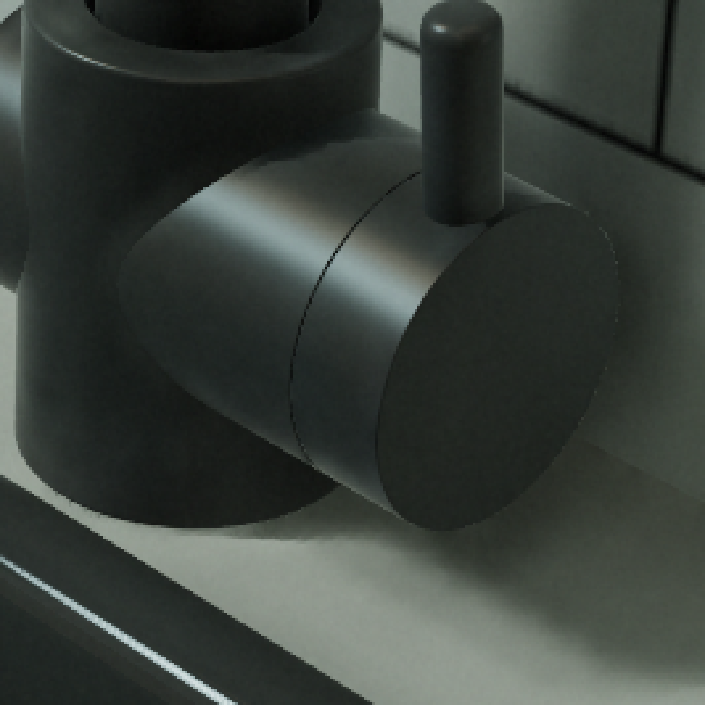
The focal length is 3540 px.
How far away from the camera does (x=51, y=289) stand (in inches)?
13.14

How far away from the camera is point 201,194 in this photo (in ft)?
1.055

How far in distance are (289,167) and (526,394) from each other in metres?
0.030

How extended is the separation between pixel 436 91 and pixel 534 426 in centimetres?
3.9

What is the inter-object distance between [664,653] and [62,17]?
0.081 meters

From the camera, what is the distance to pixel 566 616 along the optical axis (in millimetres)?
330

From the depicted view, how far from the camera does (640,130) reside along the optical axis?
33.7cm

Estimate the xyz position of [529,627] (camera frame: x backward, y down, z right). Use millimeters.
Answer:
(-329, 25, 16)

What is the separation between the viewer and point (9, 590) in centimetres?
32.7

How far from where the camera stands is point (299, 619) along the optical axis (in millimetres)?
328

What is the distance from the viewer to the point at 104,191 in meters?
0.324

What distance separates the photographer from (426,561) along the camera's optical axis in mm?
338

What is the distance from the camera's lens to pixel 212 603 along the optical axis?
330mm

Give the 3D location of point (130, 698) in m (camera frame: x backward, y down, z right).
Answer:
(-0.317, 0.031, -0.020)

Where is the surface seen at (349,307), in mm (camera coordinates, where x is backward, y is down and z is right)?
(-309, -4, 0)
